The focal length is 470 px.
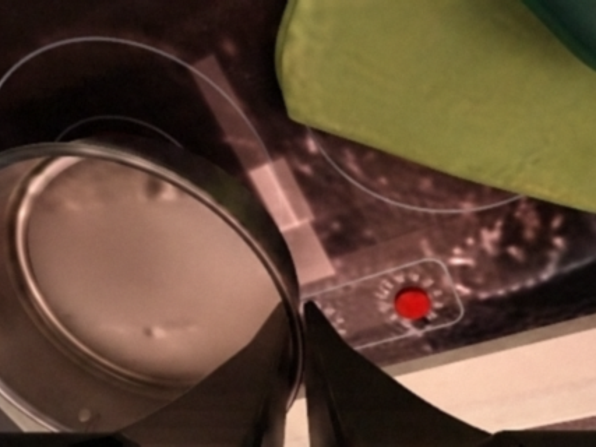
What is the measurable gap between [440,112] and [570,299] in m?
0.081

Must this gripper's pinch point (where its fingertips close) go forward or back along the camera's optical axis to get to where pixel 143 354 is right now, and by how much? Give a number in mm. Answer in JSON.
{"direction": "forward", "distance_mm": 28}

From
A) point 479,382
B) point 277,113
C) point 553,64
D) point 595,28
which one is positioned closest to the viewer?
point 595,28

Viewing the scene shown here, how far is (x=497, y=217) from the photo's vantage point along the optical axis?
14.5cm

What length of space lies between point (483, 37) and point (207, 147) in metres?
0.084

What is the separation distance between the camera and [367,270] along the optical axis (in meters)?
0.160

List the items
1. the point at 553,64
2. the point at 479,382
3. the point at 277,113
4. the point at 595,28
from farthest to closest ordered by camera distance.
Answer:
the point at 479,382 → the point at 277,113 → the point at 553,64 → the point at 595,28

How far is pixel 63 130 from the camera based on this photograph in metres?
0.150

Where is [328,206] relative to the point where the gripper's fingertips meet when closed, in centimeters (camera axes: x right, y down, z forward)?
(1.1, -3.0, 2.1)

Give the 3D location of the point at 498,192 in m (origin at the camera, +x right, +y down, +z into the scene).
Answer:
(0.060, -0.009, 0.141)

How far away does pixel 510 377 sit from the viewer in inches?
7.01

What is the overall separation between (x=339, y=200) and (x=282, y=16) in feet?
0.186

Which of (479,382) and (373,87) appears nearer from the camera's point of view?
(373,87)

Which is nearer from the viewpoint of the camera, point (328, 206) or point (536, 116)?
point (536, 116)

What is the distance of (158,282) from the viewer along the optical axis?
5.61 inches

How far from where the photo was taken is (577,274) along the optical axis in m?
0.150

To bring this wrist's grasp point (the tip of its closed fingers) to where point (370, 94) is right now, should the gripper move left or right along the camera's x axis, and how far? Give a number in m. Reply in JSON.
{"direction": "right", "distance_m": 0.020}

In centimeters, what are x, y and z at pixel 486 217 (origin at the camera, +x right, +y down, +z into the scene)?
(5.8, -0.2, 14.5)

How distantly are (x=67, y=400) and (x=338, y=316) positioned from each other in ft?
0.309

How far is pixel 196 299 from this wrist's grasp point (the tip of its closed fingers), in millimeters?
34

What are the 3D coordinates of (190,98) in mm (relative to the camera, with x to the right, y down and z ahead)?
(-32, -38, 140)

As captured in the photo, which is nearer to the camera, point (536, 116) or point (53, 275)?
point (536, 116)

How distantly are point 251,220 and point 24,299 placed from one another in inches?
3.57

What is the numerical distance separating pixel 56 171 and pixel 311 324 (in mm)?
84

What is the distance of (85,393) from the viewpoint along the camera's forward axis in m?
0.154

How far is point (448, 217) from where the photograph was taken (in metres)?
0.147

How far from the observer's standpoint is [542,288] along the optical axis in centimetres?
15.4
